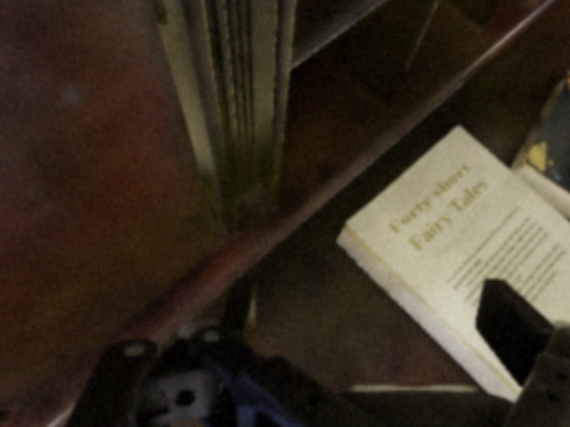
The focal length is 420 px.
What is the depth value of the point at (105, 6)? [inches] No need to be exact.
About 4 inches.
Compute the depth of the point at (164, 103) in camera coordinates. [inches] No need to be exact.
Roughly 6 inches from the viewpoint.
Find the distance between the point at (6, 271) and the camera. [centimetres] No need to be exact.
About 15 centimetres from the camera.
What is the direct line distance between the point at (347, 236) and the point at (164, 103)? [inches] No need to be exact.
Approximately 6 inches.
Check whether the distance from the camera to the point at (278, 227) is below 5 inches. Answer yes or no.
no
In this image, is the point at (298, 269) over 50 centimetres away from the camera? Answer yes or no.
no
